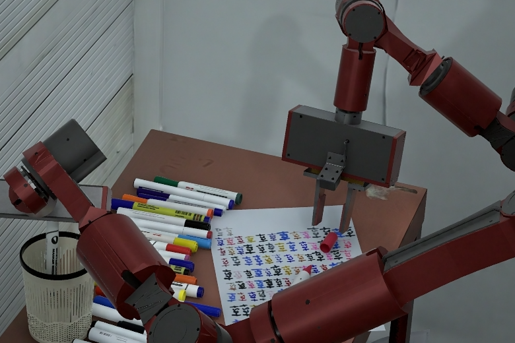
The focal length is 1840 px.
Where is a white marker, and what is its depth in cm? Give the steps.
Position in the image: (220, 194)
Opposite edges: (177, 186), (242, 199)
Apparent size = √((242 − 177)² + (199 − 186)²) = 66 px
Actual size ≈ 9.7 cm
Depth = focal length × actual size / apparent size = 1840 × 9.7 / 66 = 270.4 cm
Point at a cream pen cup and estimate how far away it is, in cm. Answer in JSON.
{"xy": [43, 316], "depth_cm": 235.7}
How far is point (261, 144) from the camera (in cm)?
334.3
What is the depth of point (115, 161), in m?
3.33
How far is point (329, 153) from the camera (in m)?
2.54
